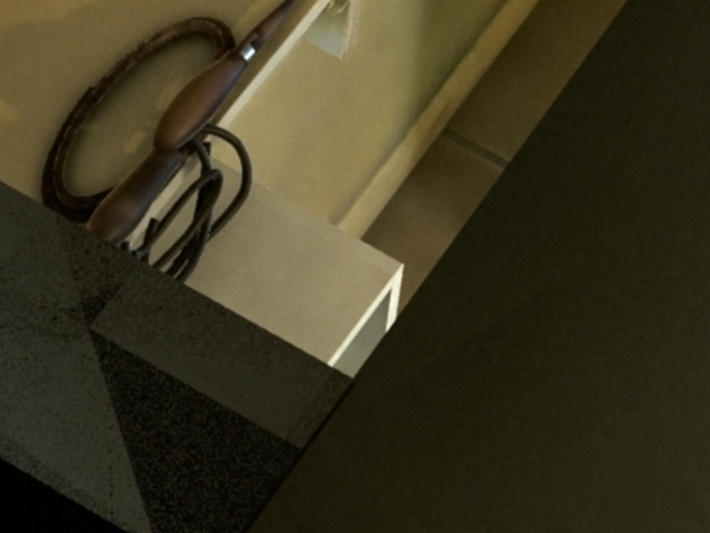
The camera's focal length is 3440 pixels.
(1) Which object has the greater depth, pixel <88, 40> or pixel <657, 19>?
a: pixel <657, 19>
b: pixel <88, 40>
Solution: b: pixel <88, 40>
(2) Who's closer to the camera, pixel <574, 143> or pixel <239, 195>?
a: pixel <239, 195>
b: pixel <574, 143>
Solution: b: pixel <574, 143>
(3) Tell me the distance from the camera to pixel <287, 251>.
a: 4.36 m
b: 2.49 m
c: 7.65 m
d: 13.39 m
Solution: b: 2.49 m
(4) Estimate the distance from the camera to pixel <85, 12>.
a: 2.48 m
b: 1.20 m
c: 1.72 m
d: 0.83 m
Solution: a: 2.48 m
(5) Judge whether pixel <528, 323> lies more than 0.53 m away from the camera.
a: No
b: Yes
Solution: b: Yes
